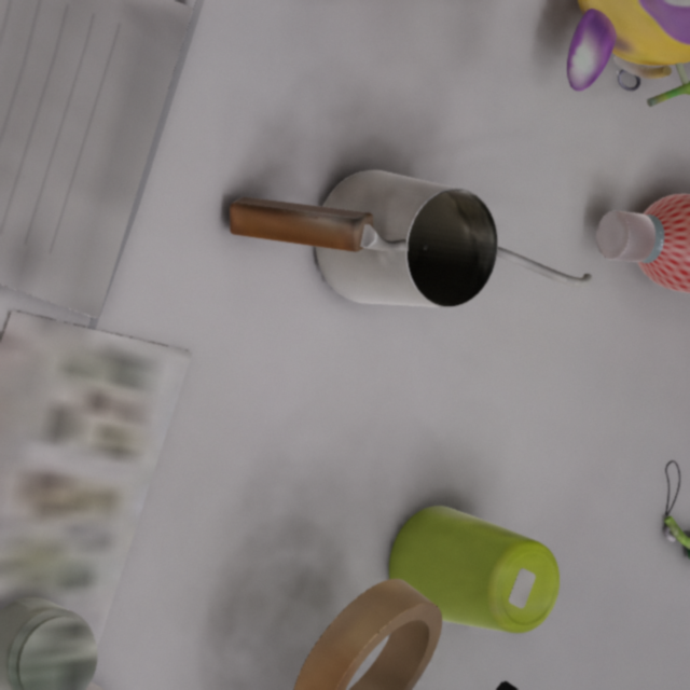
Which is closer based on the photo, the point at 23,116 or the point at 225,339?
the point at 23,116

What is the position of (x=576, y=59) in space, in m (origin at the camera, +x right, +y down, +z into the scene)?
(0.139, -0.171, 1.598)

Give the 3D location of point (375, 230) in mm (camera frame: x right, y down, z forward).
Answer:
(17, -65, 1502)

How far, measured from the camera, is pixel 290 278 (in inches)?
60.56

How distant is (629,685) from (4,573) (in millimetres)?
491

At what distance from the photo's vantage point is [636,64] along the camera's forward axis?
167.4 cm

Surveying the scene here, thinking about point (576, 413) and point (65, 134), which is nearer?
point (65, 134)

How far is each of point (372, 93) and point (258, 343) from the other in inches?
6.42

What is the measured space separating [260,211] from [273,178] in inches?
1.76

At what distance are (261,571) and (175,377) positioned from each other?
5.32 inches

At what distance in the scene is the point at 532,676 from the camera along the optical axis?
5.554 ft

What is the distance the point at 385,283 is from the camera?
1.507 m

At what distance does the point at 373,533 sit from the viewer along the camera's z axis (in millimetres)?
1599

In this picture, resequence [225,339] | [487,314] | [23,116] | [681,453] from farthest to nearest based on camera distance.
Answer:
[681,453]
[487,314]
[225,339]
[23,116]

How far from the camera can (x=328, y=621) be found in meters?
1.585

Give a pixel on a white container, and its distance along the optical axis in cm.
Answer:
(425, 265), 157.4 cm

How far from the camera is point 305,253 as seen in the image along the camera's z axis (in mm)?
1543

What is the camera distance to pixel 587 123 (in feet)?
5.465
